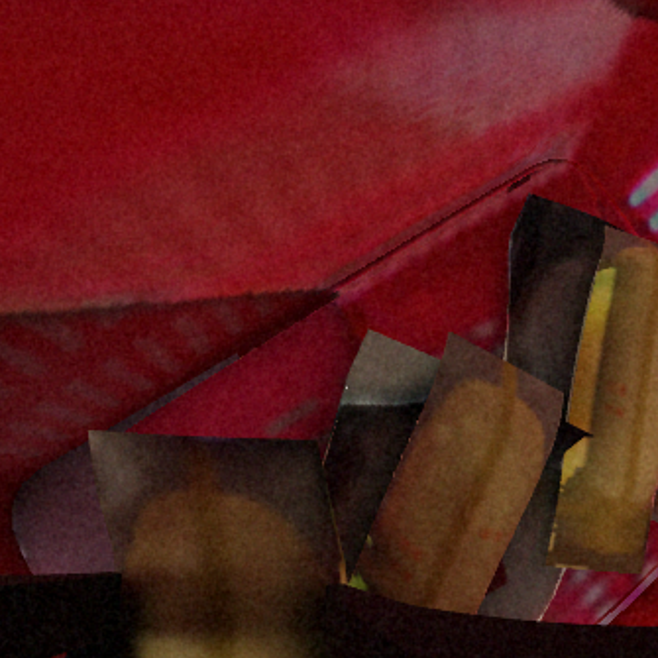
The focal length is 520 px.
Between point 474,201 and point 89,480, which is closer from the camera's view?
point 89,480

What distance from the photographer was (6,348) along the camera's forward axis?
95 millimetres

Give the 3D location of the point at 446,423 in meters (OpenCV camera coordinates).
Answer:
(0.030, 0.024, 0.127)

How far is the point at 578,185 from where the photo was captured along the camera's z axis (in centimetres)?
19.7

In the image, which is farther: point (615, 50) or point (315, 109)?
point (615, 50)

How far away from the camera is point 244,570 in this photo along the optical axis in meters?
0.068

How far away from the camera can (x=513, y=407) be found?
12.8 cm

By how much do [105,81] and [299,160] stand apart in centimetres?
5.0

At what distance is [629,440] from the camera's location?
0.137 meters

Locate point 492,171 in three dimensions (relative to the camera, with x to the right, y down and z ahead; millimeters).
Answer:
(59, -56, 175)

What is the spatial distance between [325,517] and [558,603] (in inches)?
5.69

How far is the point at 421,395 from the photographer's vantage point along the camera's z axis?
0.152 m

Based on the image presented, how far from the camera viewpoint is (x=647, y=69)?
0.145m

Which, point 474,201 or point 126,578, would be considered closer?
point 126,578

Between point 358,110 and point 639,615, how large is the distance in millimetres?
199

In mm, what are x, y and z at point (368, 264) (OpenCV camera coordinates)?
(14, -23, 183)

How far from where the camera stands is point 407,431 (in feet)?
0.482

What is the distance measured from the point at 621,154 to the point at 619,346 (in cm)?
8.9

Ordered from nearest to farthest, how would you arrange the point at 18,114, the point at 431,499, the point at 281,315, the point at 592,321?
the point at 18,114 < the point at 431,499 < the point at 592,321 < the point at 281,315

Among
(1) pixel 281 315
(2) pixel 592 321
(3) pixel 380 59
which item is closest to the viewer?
(3) pixel 380 59

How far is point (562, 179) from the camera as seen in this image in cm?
19.7

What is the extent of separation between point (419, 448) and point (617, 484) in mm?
65

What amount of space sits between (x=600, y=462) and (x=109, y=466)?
0.426ft
